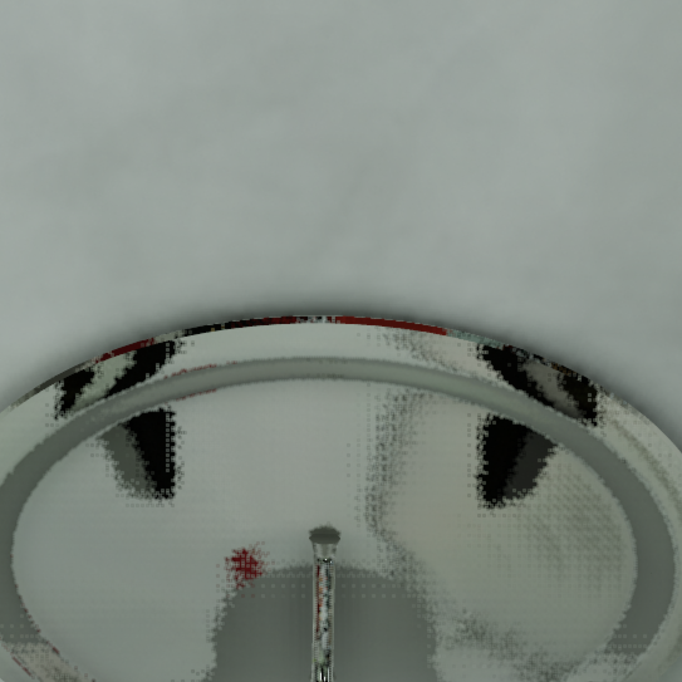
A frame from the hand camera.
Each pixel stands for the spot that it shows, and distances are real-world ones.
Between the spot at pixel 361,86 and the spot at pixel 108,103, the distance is 0.02 meters.
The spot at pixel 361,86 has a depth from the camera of 0.07 meters.
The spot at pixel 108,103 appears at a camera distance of 0.07 meters.
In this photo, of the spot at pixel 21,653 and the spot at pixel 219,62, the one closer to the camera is the spot at pixel 219,62.
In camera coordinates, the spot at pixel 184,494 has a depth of 0.11 meters.
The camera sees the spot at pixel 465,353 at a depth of 0.09 meters.
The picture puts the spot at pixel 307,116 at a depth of 0.08 meters.
